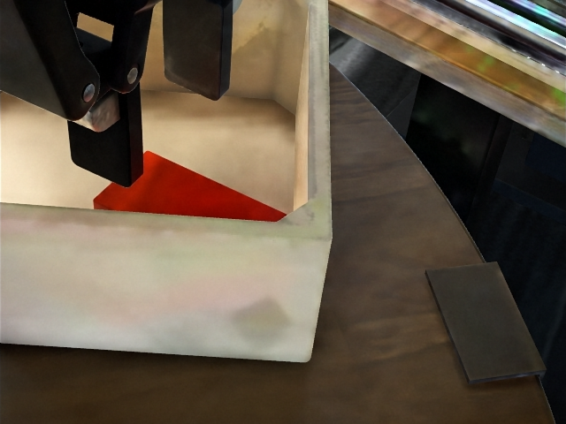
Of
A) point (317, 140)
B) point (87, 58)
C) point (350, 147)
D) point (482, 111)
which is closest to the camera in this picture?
point (87, 58)

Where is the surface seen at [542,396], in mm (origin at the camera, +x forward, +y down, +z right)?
(331, 60, 84)

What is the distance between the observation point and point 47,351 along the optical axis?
0.327 m

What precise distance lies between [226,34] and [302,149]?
50mm

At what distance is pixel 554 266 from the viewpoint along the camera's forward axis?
1822mm

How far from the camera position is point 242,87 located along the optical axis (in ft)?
1.340

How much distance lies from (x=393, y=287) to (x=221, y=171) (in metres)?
0.078

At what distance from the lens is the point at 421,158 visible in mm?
1085

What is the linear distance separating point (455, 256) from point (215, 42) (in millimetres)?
122

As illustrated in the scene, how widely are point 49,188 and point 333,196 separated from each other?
0.105 m

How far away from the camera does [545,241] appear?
6.118ft

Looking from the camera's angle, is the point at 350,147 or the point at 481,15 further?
the point at 481,15

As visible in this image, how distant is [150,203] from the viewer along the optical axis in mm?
327

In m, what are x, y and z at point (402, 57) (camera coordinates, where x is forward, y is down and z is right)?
(0.843, -0.127, 0.099)

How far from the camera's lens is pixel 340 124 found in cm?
41.6

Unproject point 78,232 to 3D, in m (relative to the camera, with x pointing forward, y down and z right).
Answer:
(0.287, 0.006, -0.058)

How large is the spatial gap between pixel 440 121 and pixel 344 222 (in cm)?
68.6

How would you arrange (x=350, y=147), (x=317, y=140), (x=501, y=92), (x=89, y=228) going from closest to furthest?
(x=89, y=228) → (x=317, y=140) → (x=350, y=147) → (x=501, y=92)

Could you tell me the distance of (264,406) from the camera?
1.048 feet

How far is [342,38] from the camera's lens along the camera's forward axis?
7.428 feet

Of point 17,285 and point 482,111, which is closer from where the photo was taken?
point 17,285

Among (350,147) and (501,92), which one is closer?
(350,147)

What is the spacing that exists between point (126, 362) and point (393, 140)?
0.488 ft
